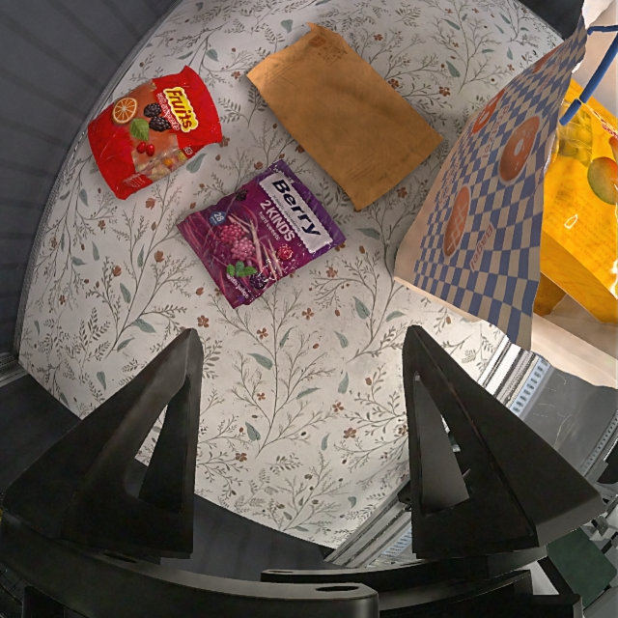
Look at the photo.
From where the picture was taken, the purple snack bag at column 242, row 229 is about 33.3 cm away.
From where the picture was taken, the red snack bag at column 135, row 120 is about 28.0 cm away.
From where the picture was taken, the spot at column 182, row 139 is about 30.3 cm away.
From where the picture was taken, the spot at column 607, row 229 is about 11.3 cm away.
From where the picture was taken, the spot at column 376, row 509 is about 42.4 cm away.
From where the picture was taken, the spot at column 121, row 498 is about 4.8 cm away.
